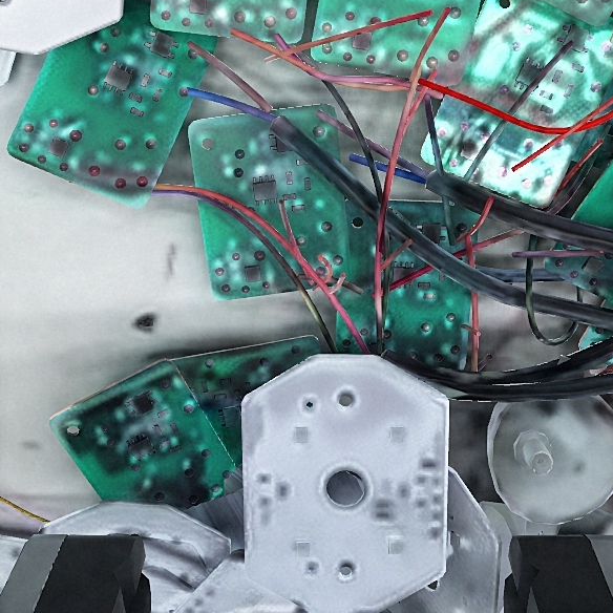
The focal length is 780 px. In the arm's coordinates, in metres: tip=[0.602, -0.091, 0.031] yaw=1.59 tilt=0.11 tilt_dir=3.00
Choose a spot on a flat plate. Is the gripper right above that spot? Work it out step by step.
Flat plate: at (400, 438)
Where the gripper would land: (325, 369)
Gap right in the picture: about 0.016 m
Gap up in the picture: about -0.015 m
Picture right, in the arm's axes = (cos(yaw), sin(yaw)) = (cos(1.59), sin(1.59)) = (-0.019, 1.000)
Picture up, in the arm's axes = (-sin(yaw), cos(yaw)) = (-1.000, -0.019)
Move = gap right * picture right + gap up * picture up = 0.016 * (-0.019, 1.000) + (-0.015) * (-1.000, -0.019) = (0.015, 0.016) m
New position = tip + move = (0.602, -0.091) + (0.015, 0.016) = (0.617, -0.075) m
Length of the move = sqrt(0.015^2 + 0.016^2) = 0.022 m
Lined up (within 0.02 m)? 0.022 >= 0.02, so no
